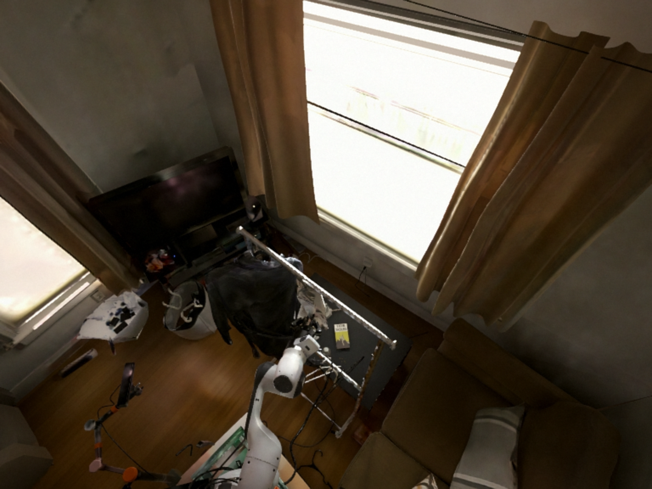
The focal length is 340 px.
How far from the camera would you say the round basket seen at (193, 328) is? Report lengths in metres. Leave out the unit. 2.62
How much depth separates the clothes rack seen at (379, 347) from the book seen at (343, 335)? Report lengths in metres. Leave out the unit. 1.16
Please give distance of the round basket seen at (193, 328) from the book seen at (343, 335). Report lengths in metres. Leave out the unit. 1.17
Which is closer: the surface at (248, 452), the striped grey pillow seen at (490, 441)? surface at (248, 452)
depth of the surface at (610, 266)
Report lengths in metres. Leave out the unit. 1.56
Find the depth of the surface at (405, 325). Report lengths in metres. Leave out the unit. 2.91
